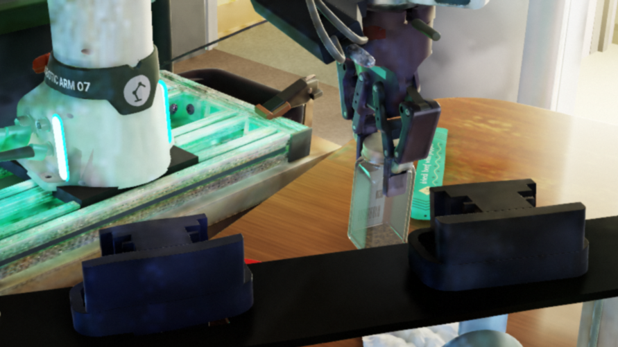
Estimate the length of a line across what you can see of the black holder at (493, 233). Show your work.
Actual span ≈ 9.7 cm
Edges: (407, 241), (584, 226)
Span in pixels = √((584 − 407)² + (241 − 226)²) = 178 px
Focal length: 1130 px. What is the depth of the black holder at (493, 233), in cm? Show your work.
Distance = focal length × actual span ÷ span in pixels = 1130 × 9.7 ÷ 178 = 61.6 cm
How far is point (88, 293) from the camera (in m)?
0.560
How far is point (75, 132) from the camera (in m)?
1.242
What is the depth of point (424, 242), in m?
0.643
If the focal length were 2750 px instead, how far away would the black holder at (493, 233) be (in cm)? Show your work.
Distance = focal length × actual span ÷ span in pixels = 2750 × 9.7 ÷ 178 = 149.9 cm
